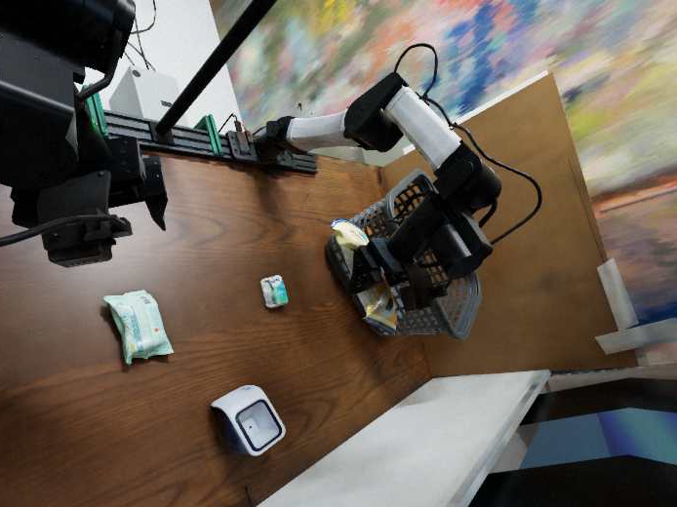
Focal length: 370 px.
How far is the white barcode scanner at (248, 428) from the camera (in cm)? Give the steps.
Actual size ≈ 13.5 cm
Opposite edges: (228, 392), (262, 452)
Size in pixels = √((262 − 228)² + (452 − 392)²) = 69 px
Distance = focal length × actual size / size in pixels = 370 × 13.5 / 69 = 72.4 cm
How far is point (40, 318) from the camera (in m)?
0.546
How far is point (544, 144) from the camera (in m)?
1.050
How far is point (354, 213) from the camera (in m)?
1.218
